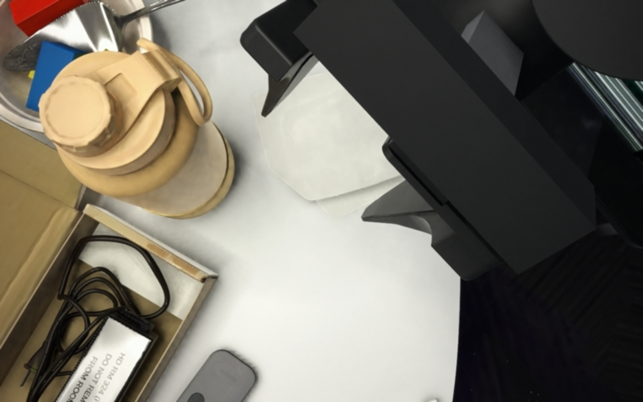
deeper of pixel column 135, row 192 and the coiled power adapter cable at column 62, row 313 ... the coiled power adapter cable at column 62, row 313
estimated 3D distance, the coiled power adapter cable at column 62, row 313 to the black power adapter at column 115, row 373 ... 7 centimeters
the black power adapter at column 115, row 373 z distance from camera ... 55 centimeters
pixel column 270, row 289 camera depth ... 61 centimeters
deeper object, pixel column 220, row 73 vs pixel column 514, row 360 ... pixel column 514, row 360
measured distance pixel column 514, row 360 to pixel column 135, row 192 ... 113 centimeters
